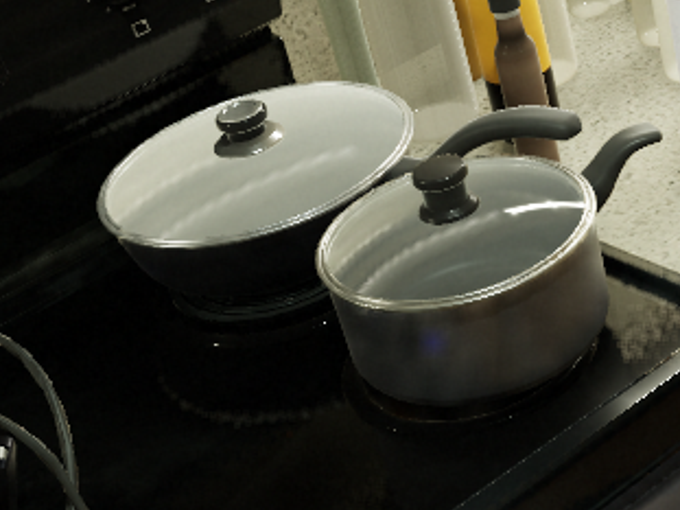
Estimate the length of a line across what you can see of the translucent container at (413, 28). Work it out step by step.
True size ≈ 8.5 cm
Edges: (369, 39), (456, 18)
Apparent size = √((456 − 369)² + (39 − 18)²) = 89 px
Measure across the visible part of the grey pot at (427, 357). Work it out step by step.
True size ≈ 17.5 cm
Edges: (354, 362), (607, 295)
Apparent size = √((607 − 354)² + (362 − 295)²) = 262 px
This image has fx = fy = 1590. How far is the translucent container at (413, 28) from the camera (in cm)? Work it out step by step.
Depth = focal length × true size ÷ apparent size = 1590 × 8.5 ÷ 89 = 151.9 cm
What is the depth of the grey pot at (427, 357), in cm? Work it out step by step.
Depth = focal length × true size ÷ apparent size = 1590 × 17.5 ÷ 262 = 106.2 cm
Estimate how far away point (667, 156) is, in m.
1.398
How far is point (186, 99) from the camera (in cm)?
142.2
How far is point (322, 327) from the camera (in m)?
1.191
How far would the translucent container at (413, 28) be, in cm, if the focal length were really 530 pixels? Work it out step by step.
Depth = focal length × true size ÷ apparent size = 530 × 8.5 ÷ 89 = 50.6 cm
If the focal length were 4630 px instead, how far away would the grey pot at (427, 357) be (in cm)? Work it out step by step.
Depth = focal length × true size ÷ apparent size = 4630 × 17.5 ÷ 262 = 309.3 cm
